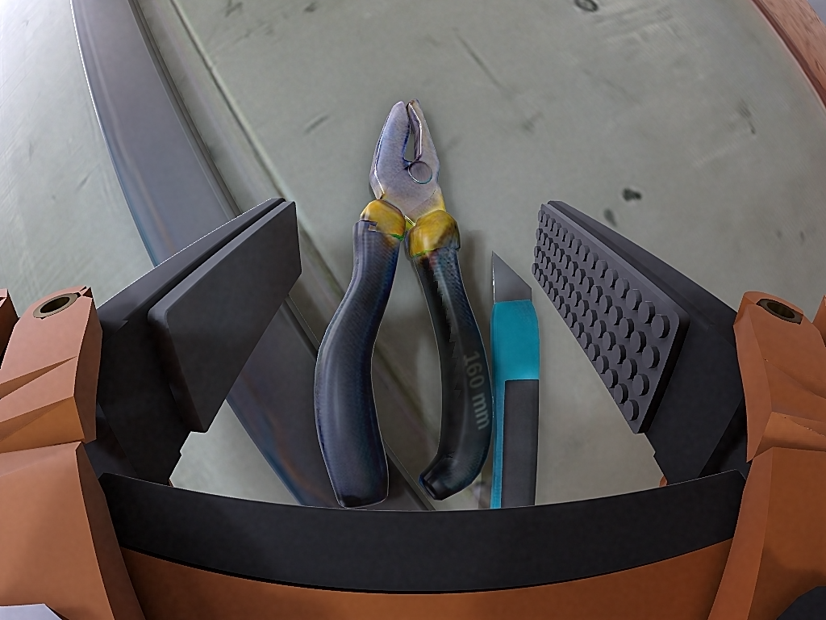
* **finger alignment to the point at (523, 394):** 43 millimetres right, 70 millimetres down
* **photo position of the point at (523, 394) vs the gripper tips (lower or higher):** lower
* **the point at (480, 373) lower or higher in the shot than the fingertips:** lower
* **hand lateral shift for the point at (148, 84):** 133 millimetres left
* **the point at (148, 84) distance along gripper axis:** 78 millimetres
